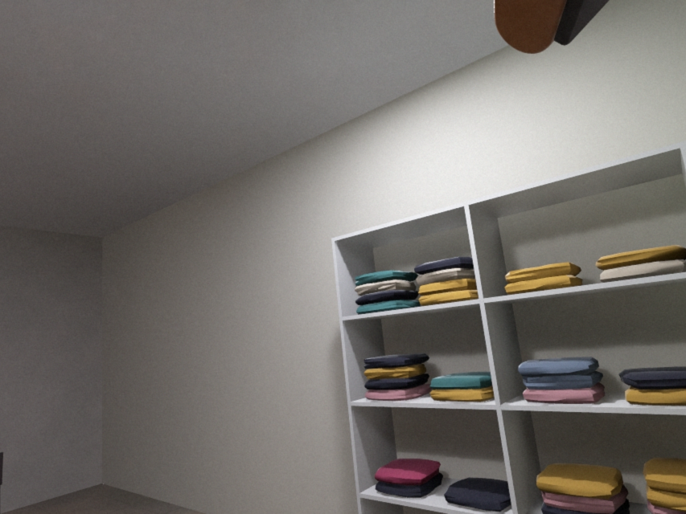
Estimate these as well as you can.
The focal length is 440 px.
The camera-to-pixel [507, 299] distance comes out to 194 cm.
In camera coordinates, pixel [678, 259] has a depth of 170 cm.
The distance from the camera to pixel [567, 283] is 184 cm.
